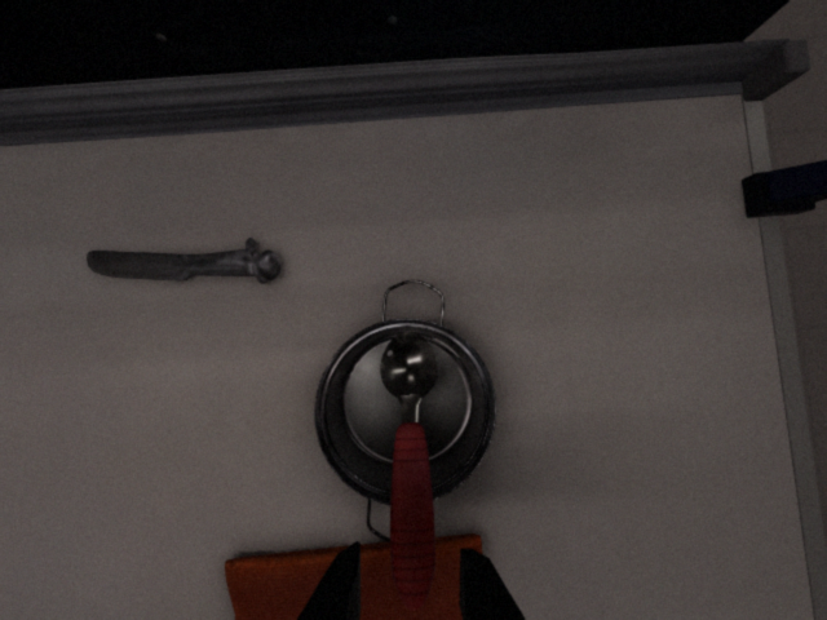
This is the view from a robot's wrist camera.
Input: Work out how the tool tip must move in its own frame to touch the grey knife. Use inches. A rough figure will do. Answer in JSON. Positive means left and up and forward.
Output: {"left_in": 6, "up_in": 5, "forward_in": 3}
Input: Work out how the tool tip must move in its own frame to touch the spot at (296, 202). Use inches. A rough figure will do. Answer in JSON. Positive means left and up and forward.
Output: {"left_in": 3, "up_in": 7, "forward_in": 3}
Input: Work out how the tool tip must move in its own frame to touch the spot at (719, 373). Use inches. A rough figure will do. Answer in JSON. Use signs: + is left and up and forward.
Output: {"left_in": -8, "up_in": 2, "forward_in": 3}
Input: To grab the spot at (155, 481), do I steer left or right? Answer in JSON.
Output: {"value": "left"}
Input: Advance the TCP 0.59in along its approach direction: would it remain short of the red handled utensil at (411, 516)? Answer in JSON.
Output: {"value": true}
